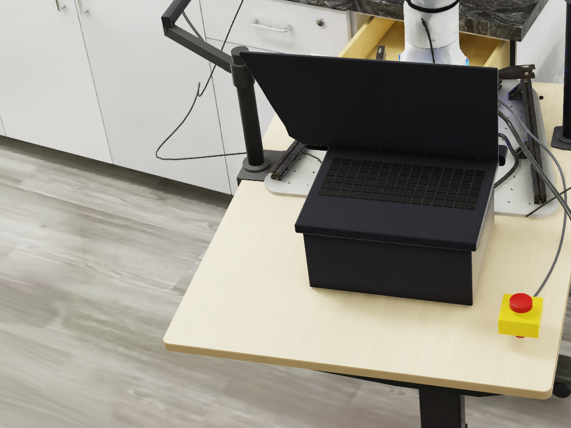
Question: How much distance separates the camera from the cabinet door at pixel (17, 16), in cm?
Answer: 382

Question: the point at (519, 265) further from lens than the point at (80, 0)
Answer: no

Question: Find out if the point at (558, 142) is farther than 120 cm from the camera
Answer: yes

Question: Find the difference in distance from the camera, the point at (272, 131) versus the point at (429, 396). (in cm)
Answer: 48

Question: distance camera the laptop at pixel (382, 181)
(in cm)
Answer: 232

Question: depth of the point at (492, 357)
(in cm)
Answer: 216

